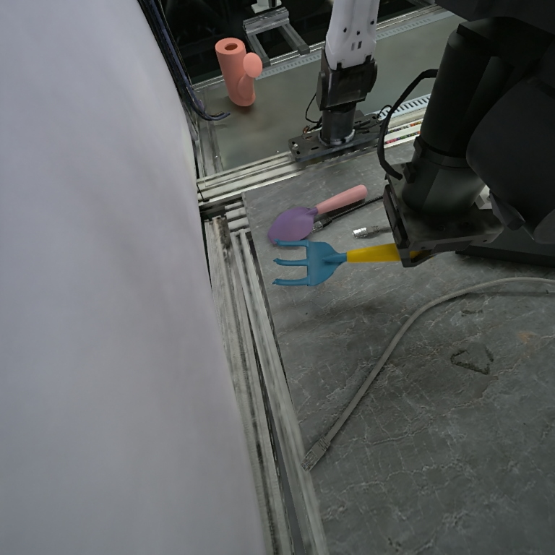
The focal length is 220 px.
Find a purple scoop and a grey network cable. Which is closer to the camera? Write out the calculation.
Purple scoop: at (290, 227), depth ≈ 38.5 cm
Grey network cable: at (313, 458), depth ≈ 25.0 cm
Compare the depths: 25.0 < 38.5
Closer: grey network cable
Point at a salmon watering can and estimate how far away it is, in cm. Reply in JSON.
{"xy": [230, 61], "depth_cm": 53.3}
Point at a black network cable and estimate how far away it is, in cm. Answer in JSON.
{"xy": [325, 222], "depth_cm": 39.5}
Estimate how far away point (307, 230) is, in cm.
38.1
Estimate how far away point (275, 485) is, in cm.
28.7
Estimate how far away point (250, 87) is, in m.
0.551
